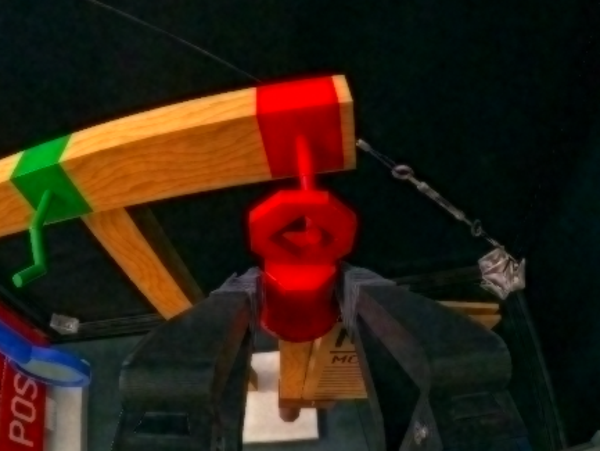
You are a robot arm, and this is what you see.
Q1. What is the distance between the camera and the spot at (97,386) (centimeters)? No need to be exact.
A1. About 44 cm.

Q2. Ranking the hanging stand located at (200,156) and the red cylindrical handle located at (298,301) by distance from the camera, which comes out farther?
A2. The hanging stand is the farther one.

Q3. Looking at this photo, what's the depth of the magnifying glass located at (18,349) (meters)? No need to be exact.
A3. Estimated at 0.20 m.

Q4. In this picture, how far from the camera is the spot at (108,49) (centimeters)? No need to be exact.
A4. Depth: 23 cm.

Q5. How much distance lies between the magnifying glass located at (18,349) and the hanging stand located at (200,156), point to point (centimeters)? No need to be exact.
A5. Somewhere around 18 cm.

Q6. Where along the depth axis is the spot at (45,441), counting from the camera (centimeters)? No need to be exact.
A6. Depth: 38 cm.

